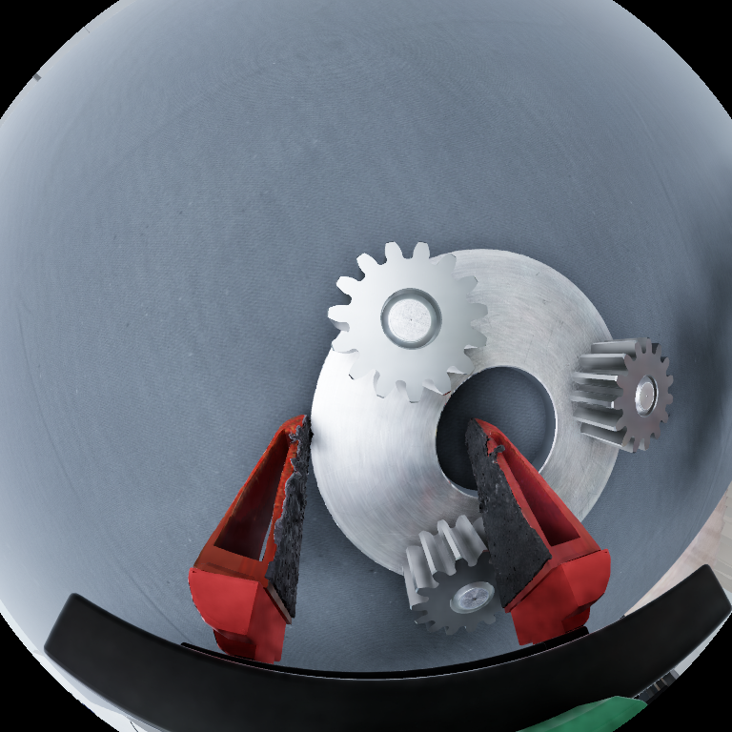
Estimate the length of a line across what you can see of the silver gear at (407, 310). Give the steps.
True size ≈ 3.6 cm
Edge pixels: (407, 259), (407, 400)
Size in the image = 400 - 259 = 141 px
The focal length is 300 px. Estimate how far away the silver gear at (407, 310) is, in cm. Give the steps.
Distance from the camera = focal length × true size / size in the image = 300 × 3.6 / 141 = 7.7 cm
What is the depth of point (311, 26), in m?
0.104
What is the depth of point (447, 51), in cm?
10.5
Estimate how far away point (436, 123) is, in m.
0.107
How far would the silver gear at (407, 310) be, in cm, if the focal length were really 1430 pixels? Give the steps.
Distance from the camera = focal length × true size / size in the image = 1430 × 3.6 / 141 = 36.5 cm
